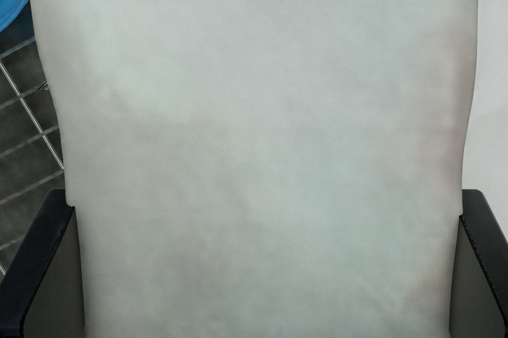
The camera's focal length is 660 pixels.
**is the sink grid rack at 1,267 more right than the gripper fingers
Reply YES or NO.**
NO

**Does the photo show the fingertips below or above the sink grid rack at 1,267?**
above

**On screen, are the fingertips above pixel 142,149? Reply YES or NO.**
NO

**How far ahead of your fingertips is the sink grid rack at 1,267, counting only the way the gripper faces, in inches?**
9.3 in

